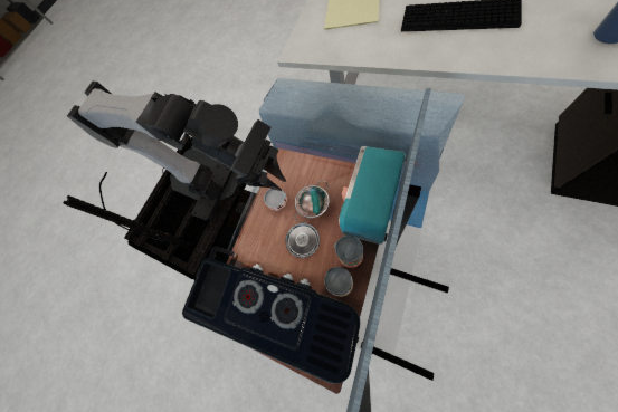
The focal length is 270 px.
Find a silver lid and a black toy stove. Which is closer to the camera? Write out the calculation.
Silver lid: pixel (309, 236), depth ≈ 76.2 cm
Black toy stove: pixel (303, 313), depth ≈ 64.7 cm
Depths: 64.7 < 76.2
Closer to the camera: black toy stove
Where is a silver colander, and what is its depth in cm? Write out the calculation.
Position in the image: (306, 203)
Edge pixels: (295, 206), (328, 196)
Size in the image = √((328 − 295)² + (206 − 196)²) = 34 px
Actual size ≈ 10.0 cm
Depth = focal length × actual size ÷ size in the image = 270 × 10.0 ÷ 34 = 79.4 cm
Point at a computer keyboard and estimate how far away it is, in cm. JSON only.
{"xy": [512, 13], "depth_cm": 87.6}
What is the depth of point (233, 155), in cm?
48.4
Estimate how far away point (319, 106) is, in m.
0.840
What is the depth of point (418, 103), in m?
0.726
